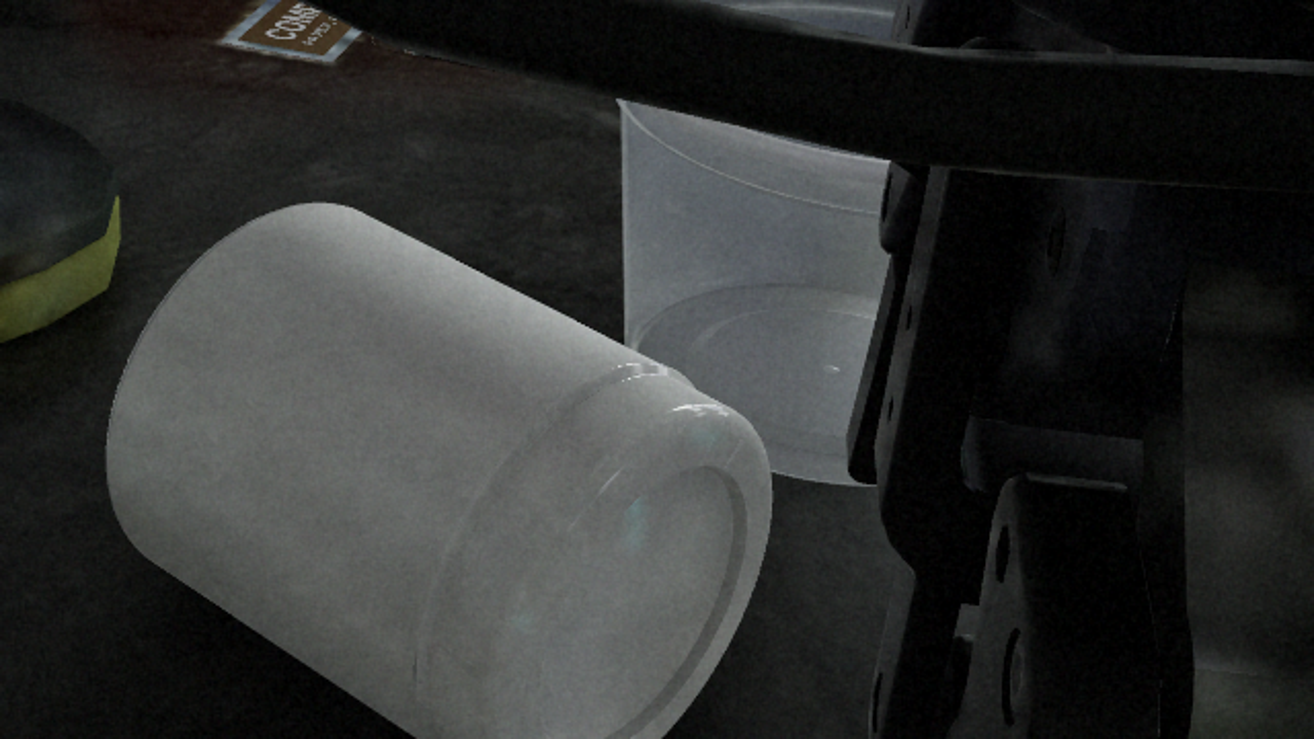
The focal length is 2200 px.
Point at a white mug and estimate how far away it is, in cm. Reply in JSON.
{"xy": [469, 487], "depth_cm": 31.7}
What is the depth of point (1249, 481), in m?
0.141
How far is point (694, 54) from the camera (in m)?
0.095
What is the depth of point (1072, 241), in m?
0.147
